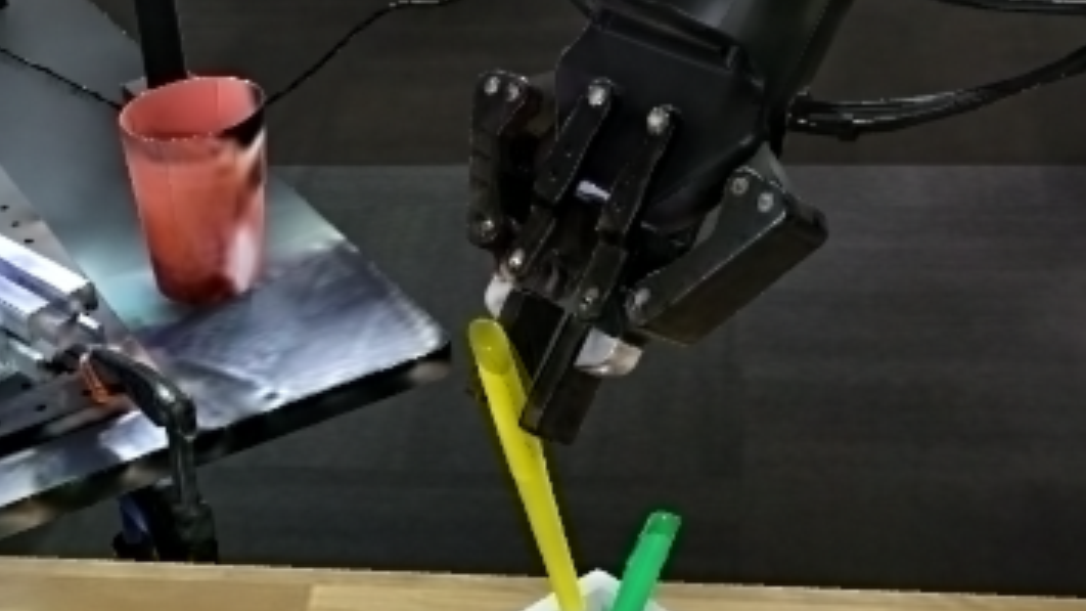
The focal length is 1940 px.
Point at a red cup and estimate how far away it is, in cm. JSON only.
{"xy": [222, 213], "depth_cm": 107.3}
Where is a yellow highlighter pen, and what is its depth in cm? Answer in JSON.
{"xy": [547, 526], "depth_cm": 65.3}
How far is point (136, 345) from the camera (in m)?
1.06
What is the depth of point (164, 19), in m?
1.26
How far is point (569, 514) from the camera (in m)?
2.15
